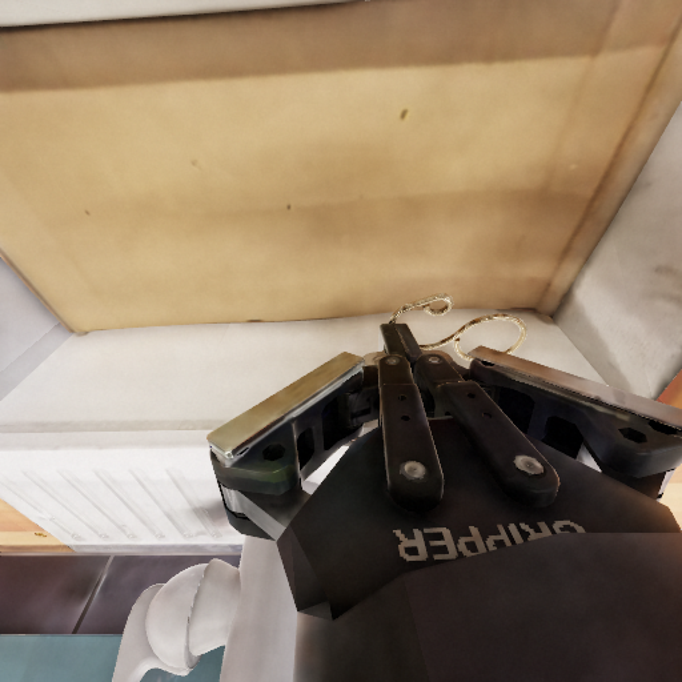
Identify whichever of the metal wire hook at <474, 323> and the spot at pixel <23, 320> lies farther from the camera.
spot at pixel <23, 320>
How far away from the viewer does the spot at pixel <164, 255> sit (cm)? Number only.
19.0
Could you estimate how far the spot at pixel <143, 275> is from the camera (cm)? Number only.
20.0
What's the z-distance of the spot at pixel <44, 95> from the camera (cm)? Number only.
13.7
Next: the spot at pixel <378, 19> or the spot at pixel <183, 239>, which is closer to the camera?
spot at pixel <378, 19>
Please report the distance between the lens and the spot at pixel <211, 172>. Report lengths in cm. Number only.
15.7
